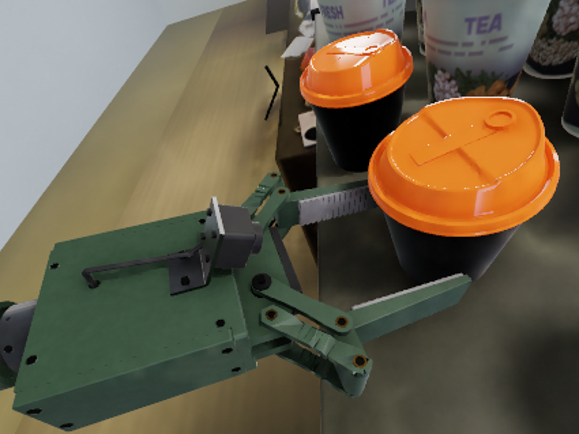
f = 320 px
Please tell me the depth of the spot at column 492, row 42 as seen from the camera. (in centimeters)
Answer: 21.6 cm
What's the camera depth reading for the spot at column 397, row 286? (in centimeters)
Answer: 21.8 cm
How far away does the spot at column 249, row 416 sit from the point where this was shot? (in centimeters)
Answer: 116.3 cm
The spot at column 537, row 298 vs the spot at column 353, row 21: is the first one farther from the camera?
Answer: Nope
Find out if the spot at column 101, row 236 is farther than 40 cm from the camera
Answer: Nope
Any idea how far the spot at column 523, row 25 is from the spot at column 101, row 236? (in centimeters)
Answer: 29.3 cm
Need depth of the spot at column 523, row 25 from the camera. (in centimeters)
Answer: 20.9 cm
